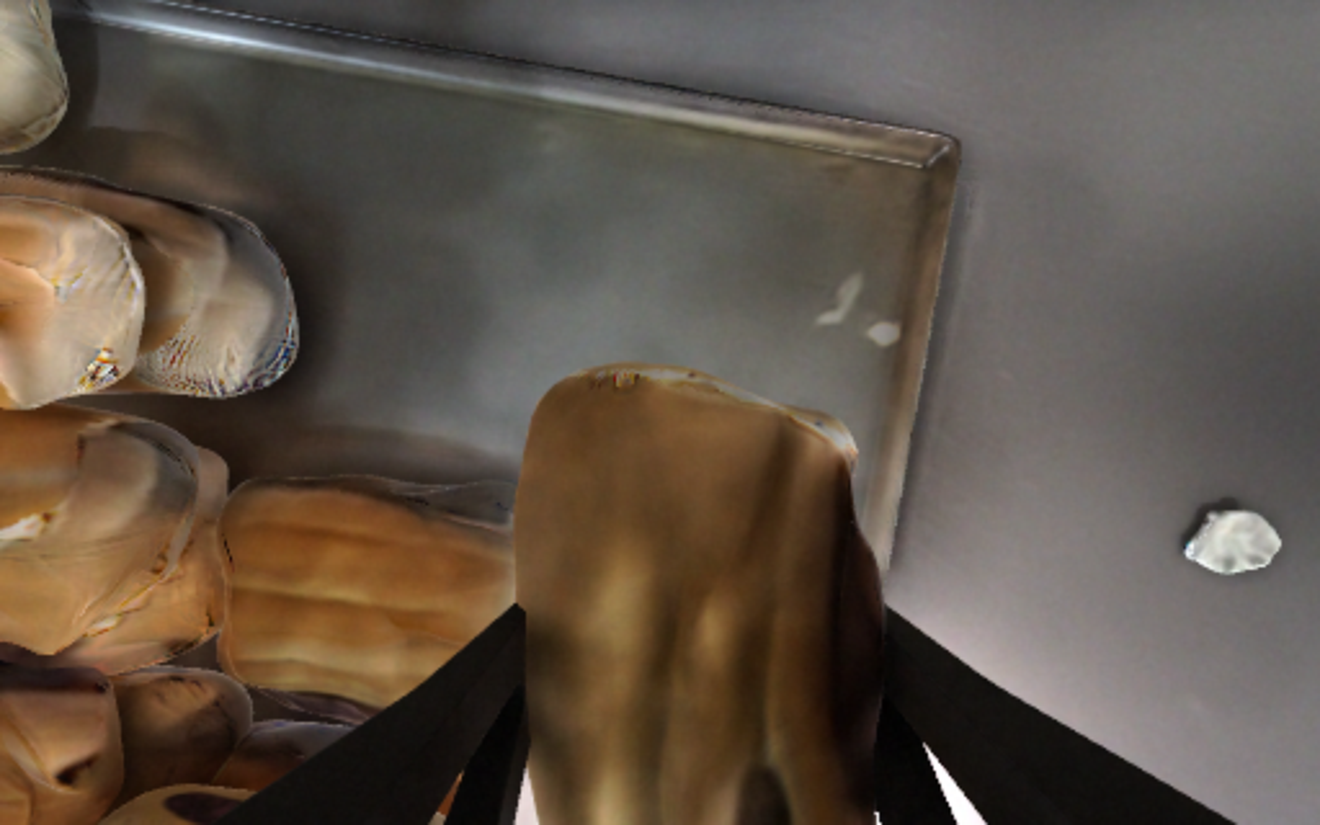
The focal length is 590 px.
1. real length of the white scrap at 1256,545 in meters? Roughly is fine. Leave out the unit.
0.03
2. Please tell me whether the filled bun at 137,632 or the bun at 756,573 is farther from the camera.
filled bun
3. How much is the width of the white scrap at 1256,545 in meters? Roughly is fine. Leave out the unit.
0.02
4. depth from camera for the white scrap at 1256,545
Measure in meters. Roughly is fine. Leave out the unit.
0.21
